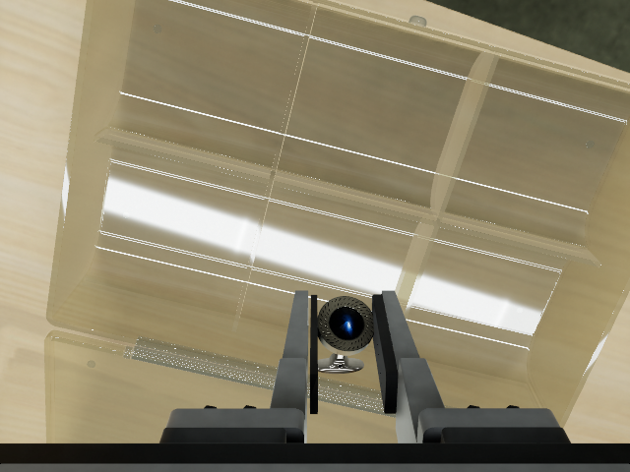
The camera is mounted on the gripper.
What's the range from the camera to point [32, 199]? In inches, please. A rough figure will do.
About 10 inches.
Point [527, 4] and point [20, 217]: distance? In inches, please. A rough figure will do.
About 28 inches.
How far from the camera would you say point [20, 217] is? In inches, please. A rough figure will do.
About 10 inches.
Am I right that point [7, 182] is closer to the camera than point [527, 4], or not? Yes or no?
Yes.
